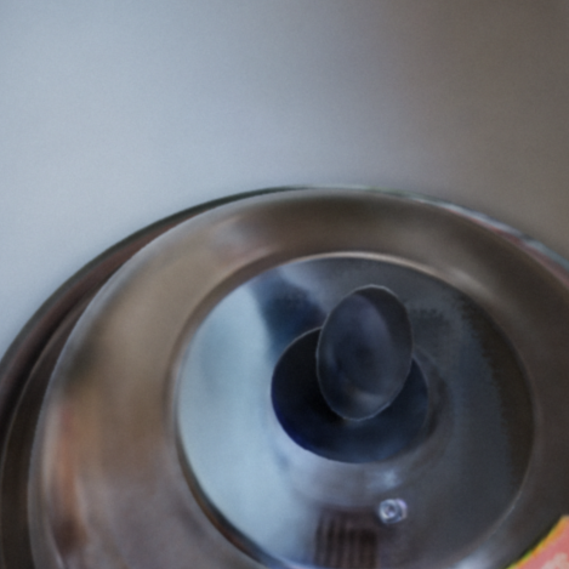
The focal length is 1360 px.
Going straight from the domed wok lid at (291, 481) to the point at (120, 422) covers 82 mm.
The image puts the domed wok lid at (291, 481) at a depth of 560 mm.
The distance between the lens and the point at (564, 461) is 577 mm.
